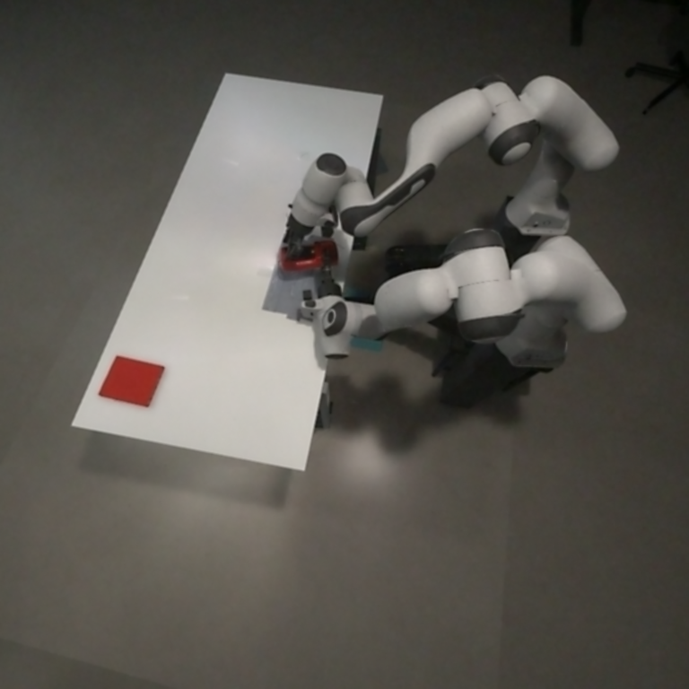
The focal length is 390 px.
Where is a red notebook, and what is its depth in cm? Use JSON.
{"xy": [122, 377], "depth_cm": 114.1}
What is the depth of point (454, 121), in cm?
85.4
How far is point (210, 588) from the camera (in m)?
1.541
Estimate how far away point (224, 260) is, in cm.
130.9
